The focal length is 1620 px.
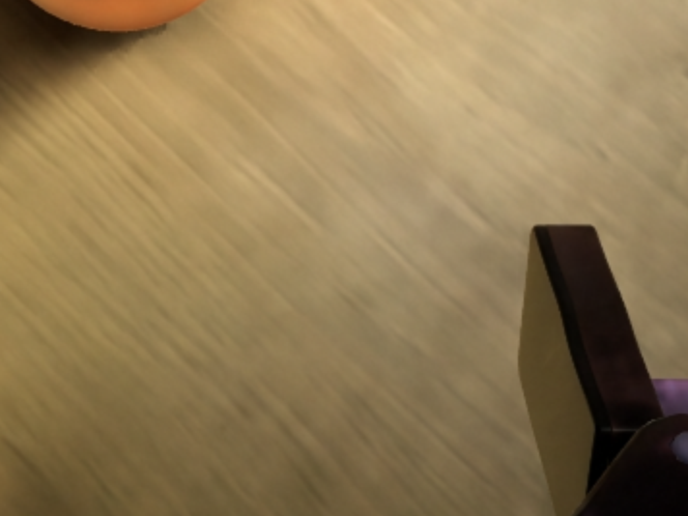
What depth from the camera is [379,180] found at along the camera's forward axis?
33.0cm

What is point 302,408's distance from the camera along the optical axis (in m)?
0.325

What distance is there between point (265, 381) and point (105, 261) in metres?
0.040

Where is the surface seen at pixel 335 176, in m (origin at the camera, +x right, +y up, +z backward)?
(-0.002, 0.016, -0.329)

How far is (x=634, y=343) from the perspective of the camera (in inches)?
6.57

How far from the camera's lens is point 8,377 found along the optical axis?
1.042ft

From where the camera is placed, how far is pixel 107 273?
0.322 meters

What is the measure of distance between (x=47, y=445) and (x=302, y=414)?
5.1cm

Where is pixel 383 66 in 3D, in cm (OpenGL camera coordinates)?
(0.8, 3.9, -33.2)

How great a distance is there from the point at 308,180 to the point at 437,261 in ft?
0.101

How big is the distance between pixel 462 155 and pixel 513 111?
0.014m

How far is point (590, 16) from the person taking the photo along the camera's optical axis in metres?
0.339

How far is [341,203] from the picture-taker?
329 millimetres

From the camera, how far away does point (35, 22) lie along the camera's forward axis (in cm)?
32.3

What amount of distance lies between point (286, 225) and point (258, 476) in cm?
5.0

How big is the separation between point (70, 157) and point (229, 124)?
1.28 inches

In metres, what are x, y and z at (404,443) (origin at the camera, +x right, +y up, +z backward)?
(0.012, -0.037, -0.327)

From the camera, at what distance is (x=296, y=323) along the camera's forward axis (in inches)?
12.84
